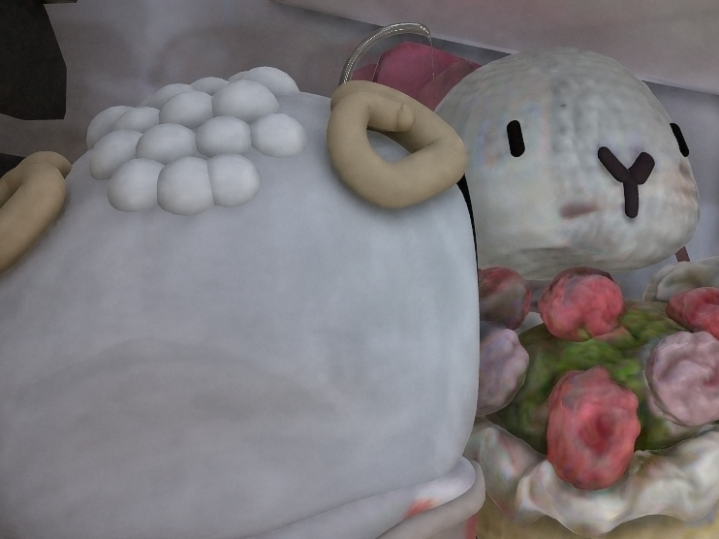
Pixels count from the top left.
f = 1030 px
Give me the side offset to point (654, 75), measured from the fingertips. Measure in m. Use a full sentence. To line the gripper up with point (654, 75), it needs to move 0.11 meters right.
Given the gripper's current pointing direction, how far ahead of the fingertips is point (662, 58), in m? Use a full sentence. In the pointing direction, the distance still to close between the jaws and point (662, 58) is 0.06 meters.
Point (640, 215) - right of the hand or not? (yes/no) Yes
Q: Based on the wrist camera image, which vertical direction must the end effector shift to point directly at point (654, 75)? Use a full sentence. In this camera frame, the fingers aim at point (654, 75) once they move up.
